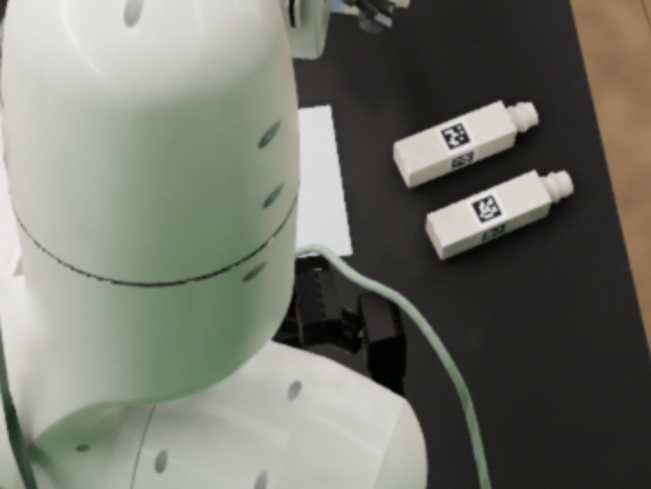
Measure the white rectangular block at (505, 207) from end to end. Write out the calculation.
True span ~ 12.8 cm
Endpoints: (430, 239), (570, 180)
Apparent span = sqrt((570 - 430)**2 + (239 - 180)**2) = 152 px
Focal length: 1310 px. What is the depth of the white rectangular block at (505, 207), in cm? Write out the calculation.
Depth = focal length * true span / apparent span = 1310 * 12.8 / 152 = 110.3 cm
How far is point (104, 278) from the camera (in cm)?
46.8
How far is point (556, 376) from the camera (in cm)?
105.5
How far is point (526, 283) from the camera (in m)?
1.085
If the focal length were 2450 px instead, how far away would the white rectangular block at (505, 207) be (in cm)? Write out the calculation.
Depth = focal length * true span / apparent span = 2450 * 12.8 / 152 = 206.3 cm
